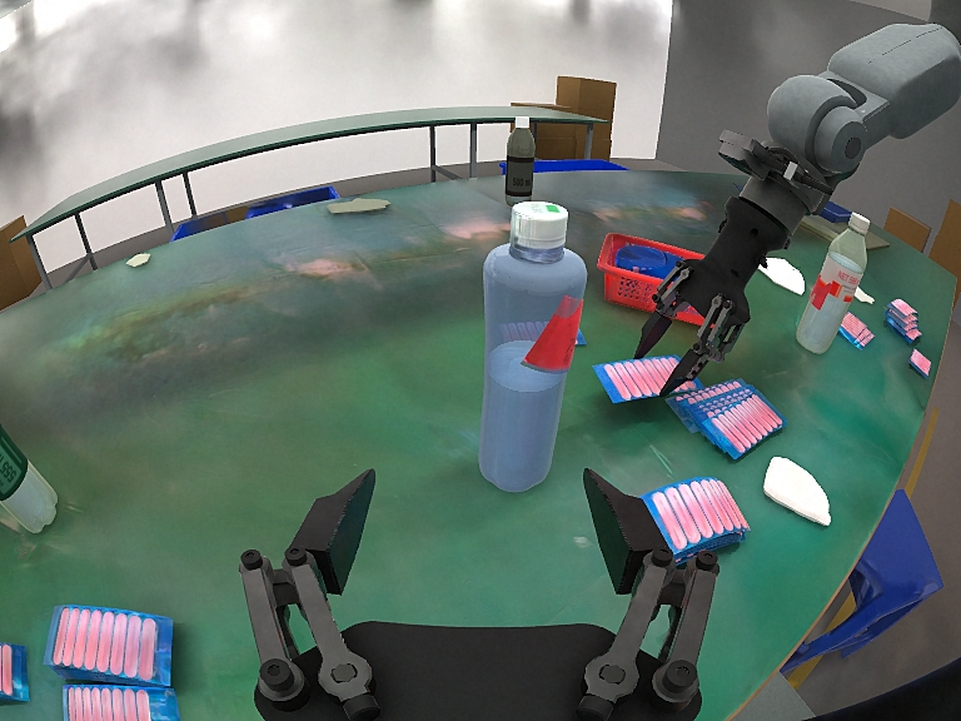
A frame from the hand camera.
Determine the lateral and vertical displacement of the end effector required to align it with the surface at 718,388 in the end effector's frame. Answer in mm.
286 millimetres to the right, 67 millimetres down
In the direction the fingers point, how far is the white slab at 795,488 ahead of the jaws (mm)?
roughly 116 millimetres
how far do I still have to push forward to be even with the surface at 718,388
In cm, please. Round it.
roughly 26 centimetres
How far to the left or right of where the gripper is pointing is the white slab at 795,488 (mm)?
314 millimetres to the right
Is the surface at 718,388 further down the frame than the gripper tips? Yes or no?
no
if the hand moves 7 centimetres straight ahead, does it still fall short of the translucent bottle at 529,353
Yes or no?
yes
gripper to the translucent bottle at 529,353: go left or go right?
right
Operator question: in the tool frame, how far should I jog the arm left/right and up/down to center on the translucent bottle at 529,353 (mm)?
30 millimetres to the right, 26 millimetres up
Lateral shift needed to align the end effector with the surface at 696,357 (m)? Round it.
0.20 metres to the right
